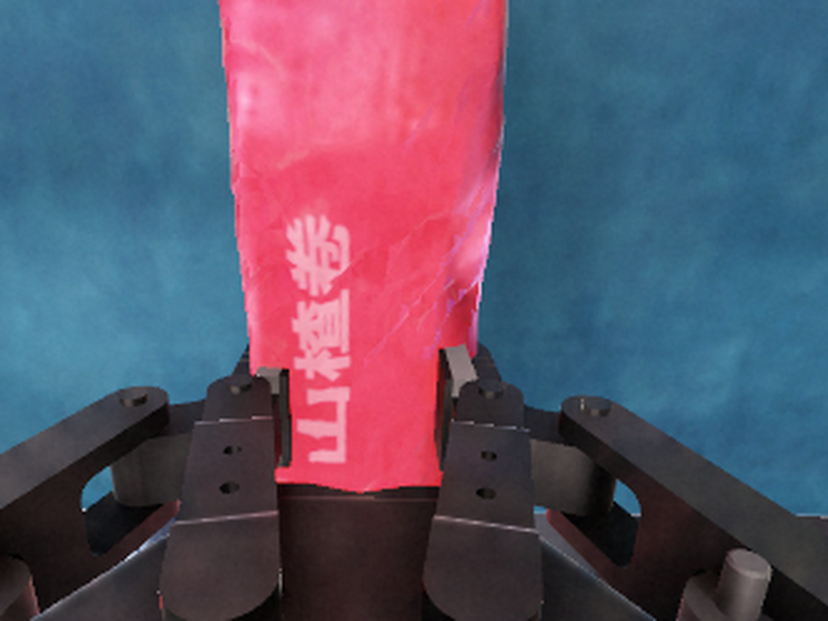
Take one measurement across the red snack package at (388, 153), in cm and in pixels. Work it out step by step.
Real size: about 5.1 cm
Endpoints: (232, 153), (501, 153)
Apparent size = 501 - 232 = 269 px
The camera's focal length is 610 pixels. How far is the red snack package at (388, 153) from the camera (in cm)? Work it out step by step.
Depth = focal length * real size / apparent size = 610 * 5.1 / 269 = 11.6 cm
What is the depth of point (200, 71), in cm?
18.8
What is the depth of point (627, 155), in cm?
19.9
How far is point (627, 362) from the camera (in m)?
0.236
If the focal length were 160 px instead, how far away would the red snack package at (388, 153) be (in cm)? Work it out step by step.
Depth = focal length * real size / apparent size = 160 * 5.1 / 269 = 3.0 cm
